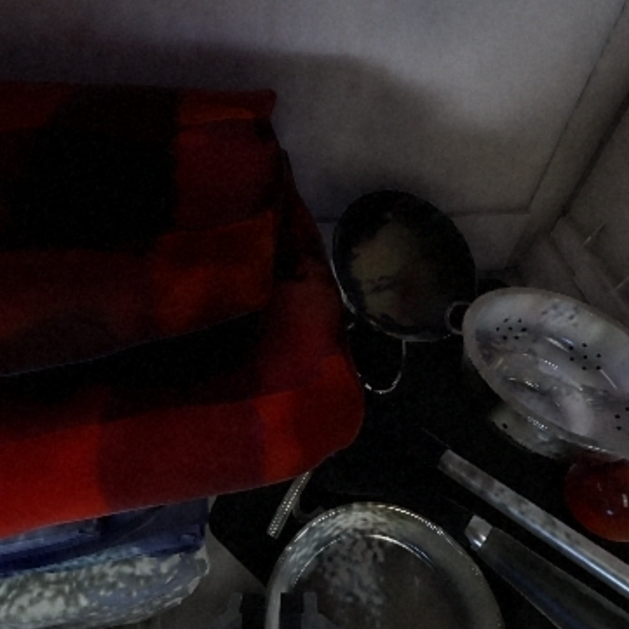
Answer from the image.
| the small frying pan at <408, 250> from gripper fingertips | 19.7 cm |
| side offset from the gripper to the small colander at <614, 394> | 17.7 cm right |
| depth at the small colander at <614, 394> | 23.6 cm |
